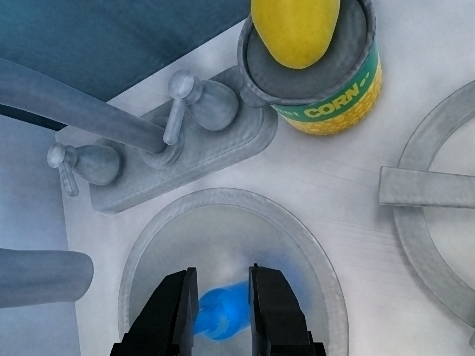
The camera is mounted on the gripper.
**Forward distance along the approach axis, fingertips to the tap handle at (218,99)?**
About 83 millimeters

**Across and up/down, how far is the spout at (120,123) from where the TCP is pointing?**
Left by 59 millimeters, up by 50 millimeters

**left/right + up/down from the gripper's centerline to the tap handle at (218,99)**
Left by 5 millimeters, up by 61 millimeters

